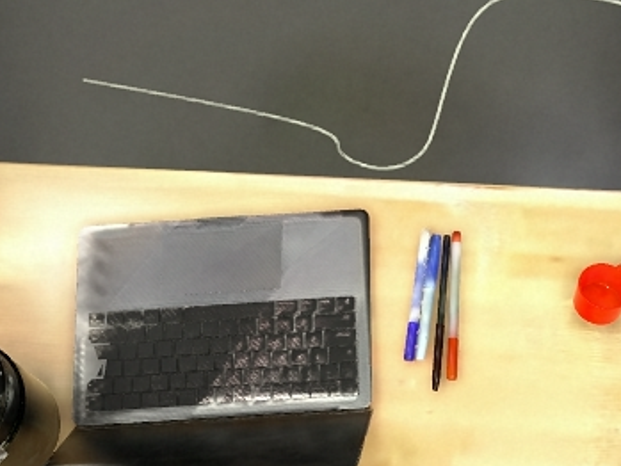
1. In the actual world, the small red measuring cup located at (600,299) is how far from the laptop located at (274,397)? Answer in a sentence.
The distance is about 0.34 meters.
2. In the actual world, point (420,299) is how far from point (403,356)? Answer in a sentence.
The distance is about 0.06 meters.
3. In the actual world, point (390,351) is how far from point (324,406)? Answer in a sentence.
The distance is about 0.09 meters.
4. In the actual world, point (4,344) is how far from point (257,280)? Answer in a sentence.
The distance is about 0.27 meters.
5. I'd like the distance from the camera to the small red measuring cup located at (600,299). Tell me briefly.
1.56 meters.
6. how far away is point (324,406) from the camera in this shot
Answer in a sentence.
The depth is 1.56 meters.
